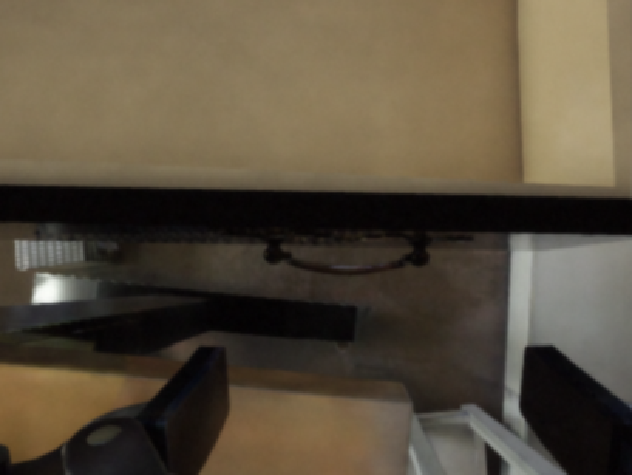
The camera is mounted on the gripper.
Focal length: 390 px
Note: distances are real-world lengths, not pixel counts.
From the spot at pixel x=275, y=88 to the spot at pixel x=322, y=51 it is 3.1 cm.
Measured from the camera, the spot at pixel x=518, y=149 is 19.8 cm away.
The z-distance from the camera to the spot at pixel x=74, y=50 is 22.1 cm.
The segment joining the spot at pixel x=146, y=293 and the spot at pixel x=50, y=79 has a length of 58.3 cm.
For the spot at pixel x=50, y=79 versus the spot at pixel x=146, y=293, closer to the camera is the spot at pixel x=50, y=79.
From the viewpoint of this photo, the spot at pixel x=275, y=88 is 21.1 cm away.
